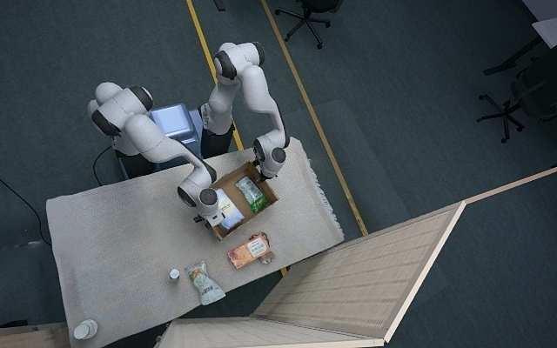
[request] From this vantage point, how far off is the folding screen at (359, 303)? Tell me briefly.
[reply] The folding screen at (359, 303) has a depth from the camera of 100 centimeters.
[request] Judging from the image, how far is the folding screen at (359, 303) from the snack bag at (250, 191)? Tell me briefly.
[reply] The distance from the folding screen at (359, 303) to the snack bag at (250, 191) is 87 centimeters.
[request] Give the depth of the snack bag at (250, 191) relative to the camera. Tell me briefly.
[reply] From the viewpoint of this photo, the snack bag at (250, 191) is 171 centimeters away.
